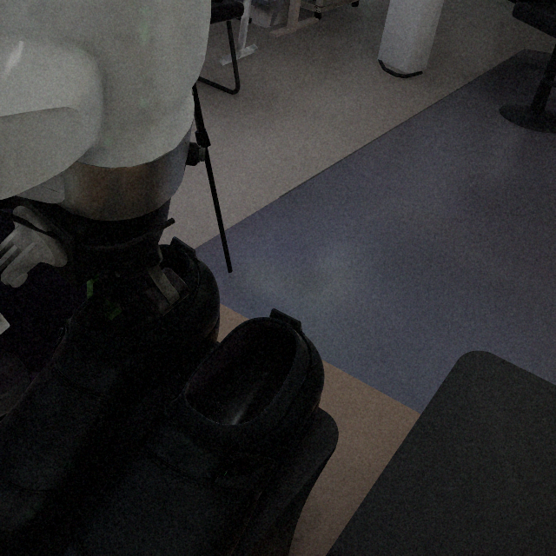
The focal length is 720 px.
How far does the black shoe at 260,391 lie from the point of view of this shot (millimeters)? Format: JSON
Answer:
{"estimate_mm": 550}
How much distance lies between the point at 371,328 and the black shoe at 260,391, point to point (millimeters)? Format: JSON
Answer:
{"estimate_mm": 1773}
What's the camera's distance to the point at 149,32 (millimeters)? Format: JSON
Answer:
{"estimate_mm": 290}
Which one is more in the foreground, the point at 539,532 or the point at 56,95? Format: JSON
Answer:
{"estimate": "point at 56,95"}
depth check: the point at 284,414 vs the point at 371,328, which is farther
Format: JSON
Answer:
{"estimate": "point at 371,328"}
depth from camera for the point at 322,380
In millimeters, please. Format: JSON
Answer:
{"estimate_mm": 531}
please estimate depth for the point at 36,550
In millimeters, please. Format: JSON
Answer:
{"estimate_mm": 505}
